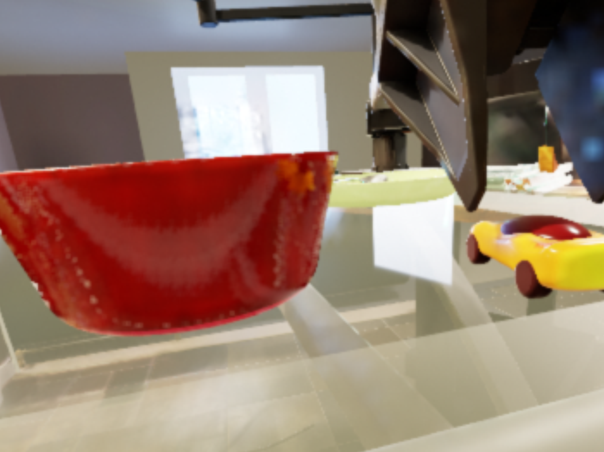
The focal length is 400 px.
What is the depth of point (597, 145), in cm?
13.8
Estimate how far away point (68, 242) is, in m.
0.097
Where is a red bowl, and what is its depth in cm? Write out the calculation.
Pixel: (233, 256)
Opposite edges: (15, 257), (322, 236)
Span in the image = sqrt((322 - 15)^2 + (257 - 236)^2) = 308 px
Real span: about 8.8 cm
Distance = focal length * real span / span in the image = 400 * 8.8 / 308 = 11.4 cm
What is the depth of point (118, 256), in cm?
9.9
